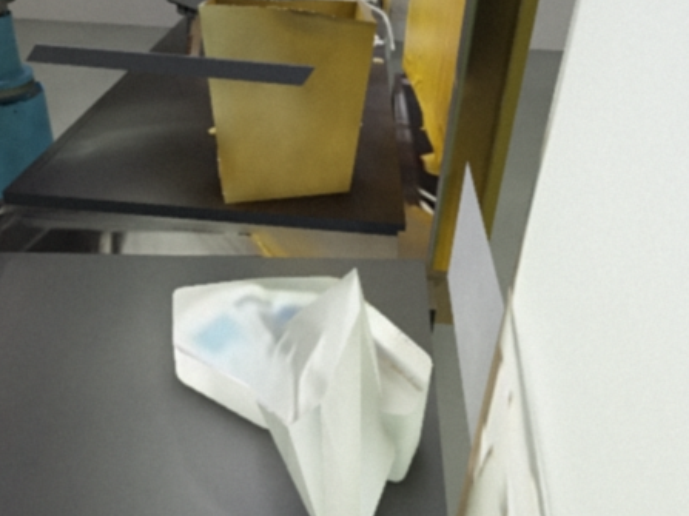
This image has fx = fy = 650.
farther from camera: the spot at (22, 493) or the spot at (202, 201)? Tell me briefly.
The spot at (202, 201) is deeper.
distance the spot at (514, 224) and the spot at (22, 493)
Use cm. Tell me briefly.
Approximately 192.8cm.
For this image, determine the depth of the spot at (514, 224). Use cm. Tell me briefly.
The depth is 212.7cm.
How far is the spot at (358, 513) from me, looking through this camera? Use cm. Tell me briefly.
Maybe 32.0cm.
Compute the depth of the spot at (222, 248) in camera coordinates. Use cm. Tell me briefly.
Approximately 58.5cm.
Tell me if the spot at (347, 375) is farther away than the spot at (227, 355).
No.
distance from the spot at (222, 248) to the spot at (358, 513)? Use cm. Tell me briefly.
Just about 31.8cm.
